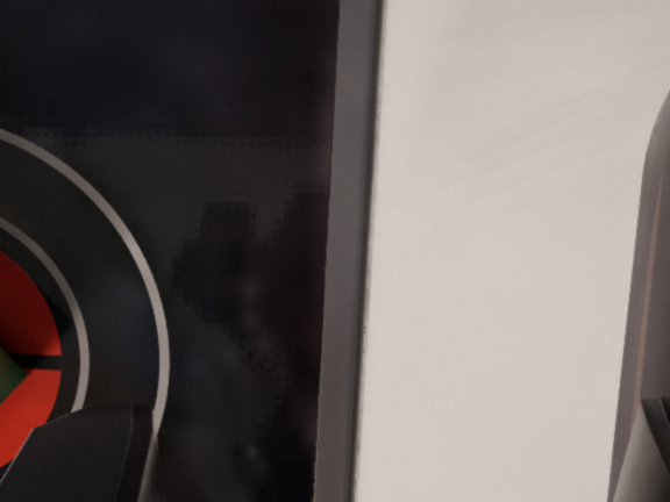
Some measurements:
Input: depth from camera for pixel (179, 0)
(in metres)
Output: Around 0.176 metres.
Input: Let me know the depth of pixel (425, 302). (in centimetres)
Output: Its depth is about 19.1 centimetres.
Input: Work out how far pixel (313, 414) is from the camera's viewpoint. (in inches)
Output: Roughly 7.5 inches from the viewpoint.
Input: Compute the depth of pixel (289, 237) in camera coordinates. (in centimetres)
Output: It's 18.4 centimetres away.
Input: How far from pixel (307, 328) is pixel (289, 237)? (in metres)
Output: Estimated: 0.018 metres.
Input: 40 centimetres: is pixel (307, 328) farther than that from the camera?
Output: Nope
